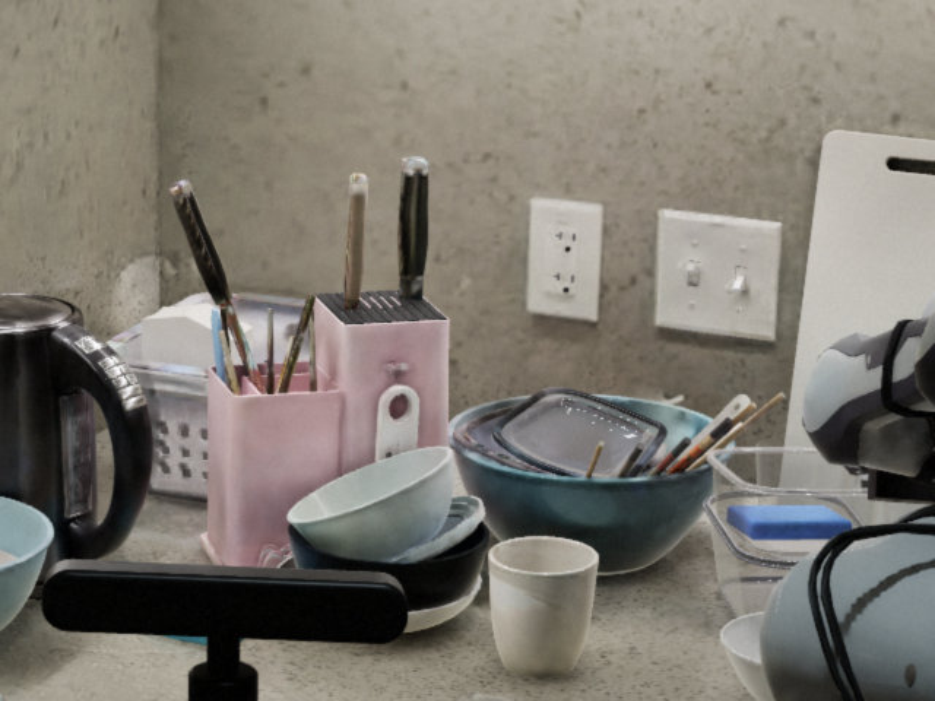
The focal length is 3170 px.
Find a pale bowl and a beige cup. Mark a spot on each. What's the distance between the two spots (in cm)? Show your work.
Pale bowl: pixel (363, 520), depth ≈ 262.3 cm
Beige cup: pixel (536, 598), depth ≈ 255.5 cm
Gap in the image plane ≈ 15.4 cm
Depth gap = 262.3 − 255.5 = 6.8 cm
Straight-line distance = √(gap in the image plane² + depth gap²) = √(15.4² + 6.8²) = 16.8 cm
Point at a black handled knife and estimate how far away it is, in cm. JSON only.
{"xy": [214, 269], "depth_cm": 279.3}
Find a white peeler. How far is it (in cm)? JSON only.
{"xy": [386, 447], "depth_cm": 277.0}
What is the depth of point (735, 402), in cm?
289.3
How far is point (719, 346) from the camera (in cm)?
305.7
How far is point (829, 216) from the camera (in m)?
2.955
